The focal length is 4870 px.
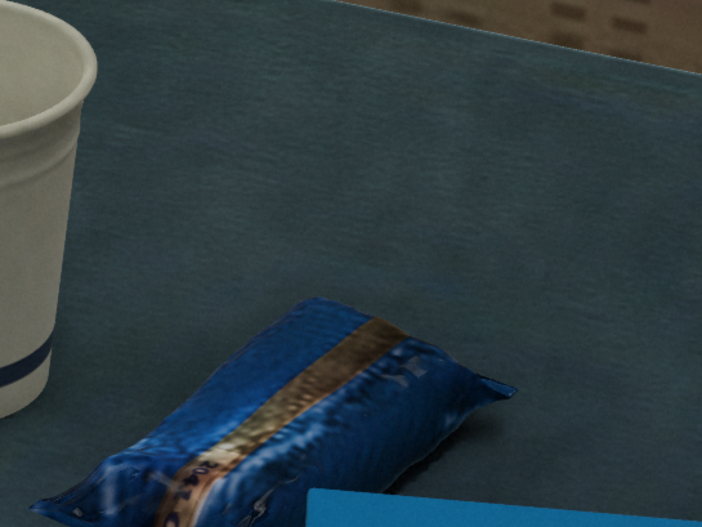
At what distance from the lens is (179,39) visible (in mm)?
1344

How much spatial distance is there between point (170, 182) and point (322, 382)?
0.153 meters

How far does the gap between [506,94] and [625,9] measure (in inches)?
15.90

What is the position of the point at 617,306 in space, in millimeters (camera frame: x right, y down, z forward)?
(67, 11, 1229)

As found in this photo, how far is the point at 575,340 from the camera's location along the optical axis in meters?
1.213

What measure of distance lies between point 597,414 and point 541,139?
5.44 inches

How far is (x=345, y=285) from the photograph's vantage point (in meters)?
1.233

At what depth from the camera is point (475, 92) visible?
1324 millimetres

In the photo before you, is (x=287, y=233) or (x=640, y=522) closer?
(x=640, y=522)

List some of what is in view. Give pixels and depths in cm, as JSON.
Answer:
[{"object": "blue snack packet", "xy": [240, 495], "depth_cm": 109.4}]

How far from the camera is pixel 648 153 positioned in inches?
51.10

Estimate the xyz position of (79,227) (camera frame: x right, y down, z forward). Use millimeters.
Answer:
(-70, -9, 1253)

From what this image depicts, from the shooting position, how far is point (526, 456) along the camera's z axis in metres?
1.166

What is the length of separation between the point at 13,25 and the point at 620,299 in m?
0.173

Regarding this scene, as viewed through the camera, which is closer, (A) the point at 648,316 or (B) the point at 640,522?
(B) the point at 640,522

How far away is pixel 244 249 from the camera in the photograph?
124.6 cm

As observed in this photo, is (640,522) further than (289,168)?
No

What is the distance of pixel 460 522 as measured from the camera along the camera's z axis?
103.9cm
